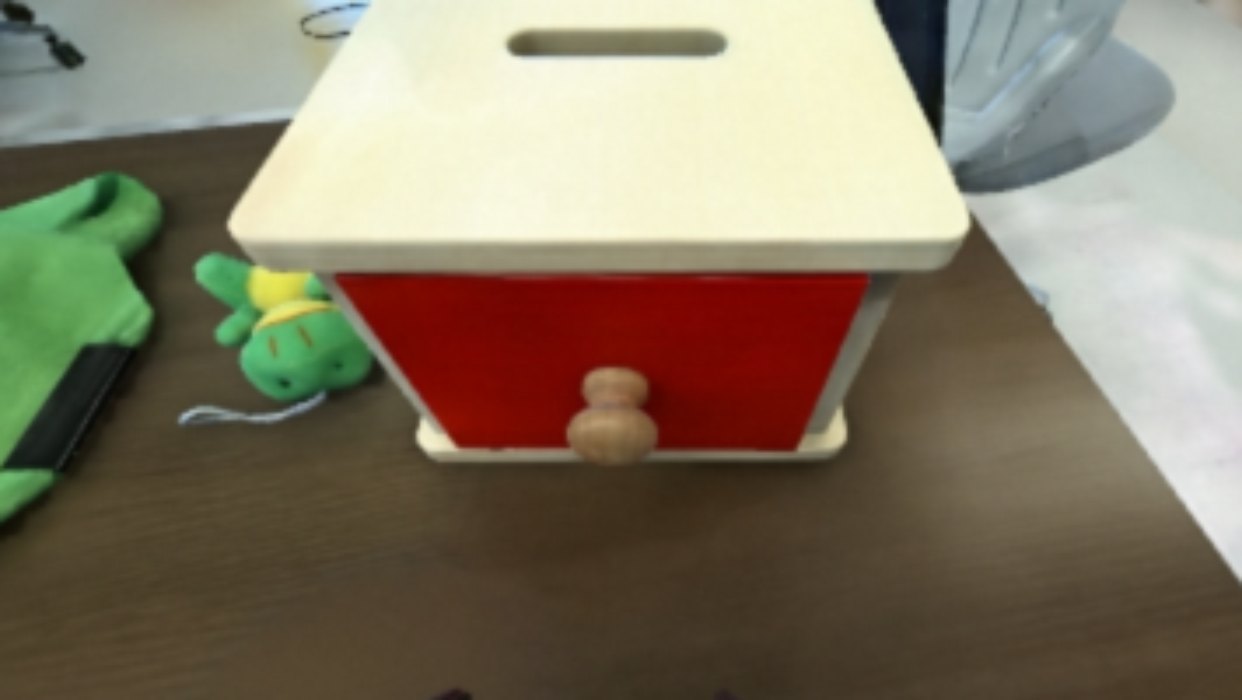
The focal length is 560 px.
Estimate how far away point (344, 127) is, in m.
0.129
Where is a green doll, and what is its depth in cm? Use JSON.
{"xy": [292, 334], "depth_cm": 19.2}
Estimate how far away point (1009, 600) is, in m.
0.171
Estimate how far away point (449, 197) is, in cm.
11.5
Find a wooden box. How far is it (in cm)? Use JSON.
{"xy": [652, 96], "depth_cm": 13.6}
